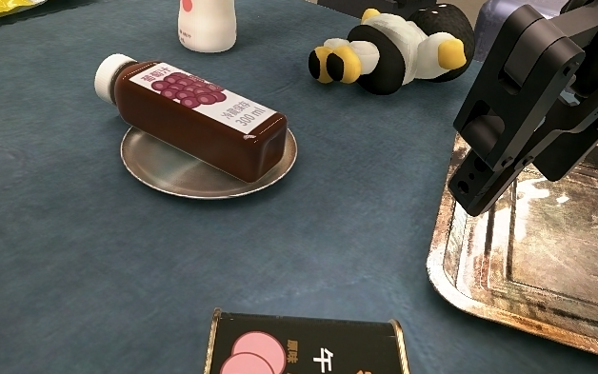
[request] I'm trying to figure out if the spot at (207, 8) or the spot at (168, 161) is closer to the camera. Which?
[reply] spot at (168, 161)
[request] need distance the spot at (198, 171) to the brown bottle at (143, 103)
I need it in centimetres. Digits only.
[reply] 7
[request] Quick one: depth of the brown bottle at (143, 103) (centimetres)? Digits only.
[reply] 44
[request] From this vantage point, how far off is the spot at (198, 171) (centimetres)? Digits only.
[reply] 44
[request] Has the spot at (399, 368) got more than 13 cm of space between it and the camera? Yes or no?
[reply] yes
